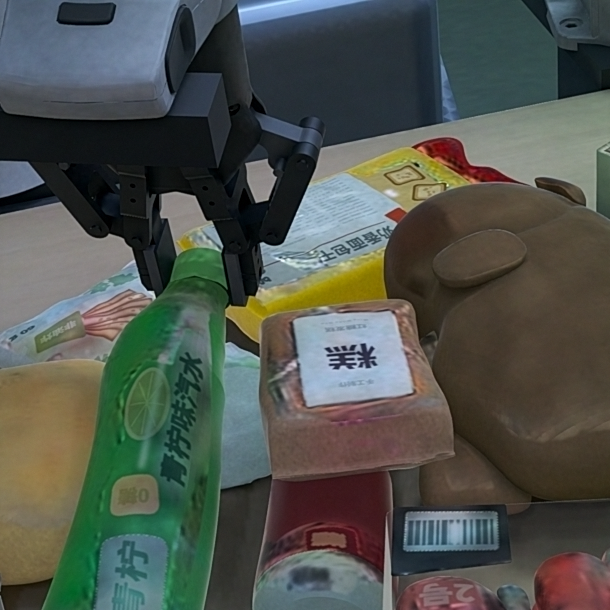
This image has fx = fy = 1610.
Is it pixel 59,609 or pixel 287,40 that's closer to the camera?
Pretty sure it's pixel 59,609.
The bread package at 365,358 is how far from the camera?
The depth is 27.9 in.
What's the depth of the green container at 128,551 in this frame?
Maybe 25.4 in.
Compute the depth of pixel 243,3 in camera coordinates.
That's 47.1 in.
Pixel 450,292 or pixel 432,5: which one is farther away from the camera?
Pixel 432,5.
How far is it from the bread package at 365,358 over to the green container at 128,551?
It comes to 5.4 in.
Find the depth of pixel 335,394.
26.9 in.
